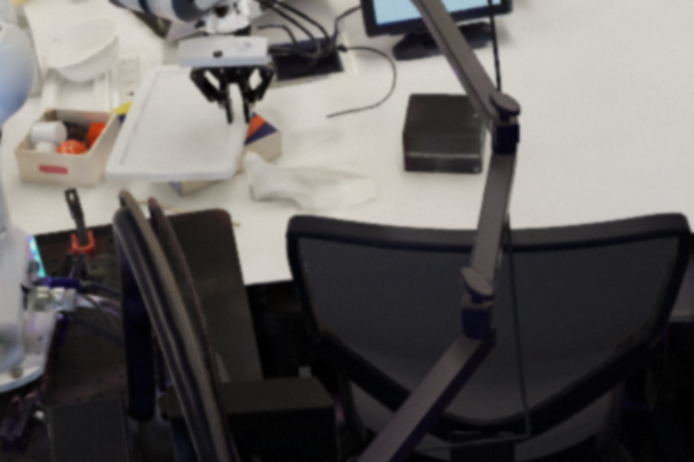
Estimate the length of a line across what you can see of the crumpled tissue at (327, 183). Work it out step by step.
True size ≈ 19.4 cm
Endpoints: (248, 177), (376, 188)
Size in pixels = √((376 − 248)² + (188 − 177)²) = 128 px
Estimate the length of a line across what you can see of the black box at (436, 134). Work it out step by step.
True size ≈ 12.2 cm
Endpoints: (402, 134), (485, 134)
Size in pixels = 485 − 402 = 83 px
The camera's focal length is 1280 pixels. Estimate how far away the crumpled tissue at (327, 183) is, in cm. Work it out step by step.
Distance from the camera = focal length × true size / size in pixels = 1280 × 19.4 / 128 = 194.0 cm
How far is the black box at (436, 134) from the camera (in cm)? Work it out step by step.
Distance from the camera = focal length × true size / size in pixels = 1280 × 12.2 / 83 = 188.1 cm
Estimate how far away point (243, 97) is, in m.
1.980
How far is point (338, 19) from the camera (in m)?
2.358
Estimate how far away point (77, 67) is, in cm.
223.9
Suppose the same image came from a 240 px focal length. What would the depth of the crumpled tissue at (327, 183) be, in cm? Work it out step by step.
Distance from the camera = focal length × true size / size in pixels = 240 × 19.4 / 128 = 36.4 cm
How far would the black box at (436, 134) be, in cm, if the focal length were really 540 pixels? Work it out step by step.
Distance from the camera = focal length × true size / size in pixels = 540 × 12.2 / 83 = 79.4 cm
